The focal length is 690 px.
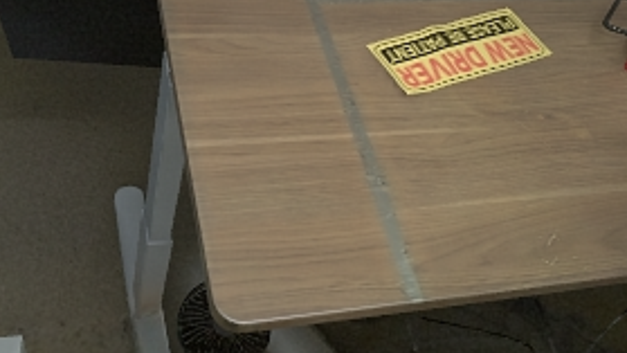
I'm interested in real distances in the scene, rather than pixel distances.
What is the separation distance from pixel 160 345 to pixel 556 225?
94.2 centimetres

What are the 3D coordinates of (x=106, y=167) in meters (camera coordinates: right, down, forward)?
(-0.534, -0.022, 1.746)

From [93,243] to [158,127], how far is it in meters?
0.704

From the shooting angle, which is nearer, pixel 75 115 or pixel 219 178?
pixel 219 178

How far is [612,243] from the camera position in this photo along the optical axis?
869 millimetres

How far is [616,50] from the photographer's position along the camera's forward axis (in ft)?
3.564

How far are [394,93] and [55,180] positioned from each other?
42.56 inches

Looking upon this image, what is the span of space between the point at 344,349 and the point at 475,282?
2.992 feet

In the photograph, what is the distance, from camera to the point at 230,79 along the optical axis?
0.862 metres

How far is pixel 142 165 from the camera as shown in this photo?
70.01 inches

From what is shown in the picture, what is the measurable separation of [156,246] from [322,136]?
52.9 centimetres

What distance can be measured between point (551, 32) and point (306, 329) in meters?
0.894

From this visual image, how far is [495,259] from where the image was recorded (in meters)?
0.812

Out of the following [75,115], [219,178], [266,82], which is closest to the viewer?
[219,178]

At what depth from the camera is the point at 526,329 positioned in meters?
1.809

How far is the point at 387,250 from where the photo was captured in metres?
0.781

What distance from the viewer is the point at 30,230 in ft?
5.241

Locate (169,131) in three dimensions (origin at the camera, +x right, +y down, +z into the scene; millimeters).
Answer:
(-207, -64, 979)

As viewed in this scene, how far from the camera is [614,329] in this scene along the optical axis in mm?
1877

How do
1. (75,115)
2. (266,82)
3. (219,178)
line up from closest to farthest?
(219,178) < (266,82) < (75,115)

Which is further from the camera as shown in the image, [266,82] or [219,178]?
[266,82]

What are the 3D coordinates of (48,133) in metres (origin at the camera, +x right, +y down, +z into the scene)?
(-0.697, -0.111, 1.756)
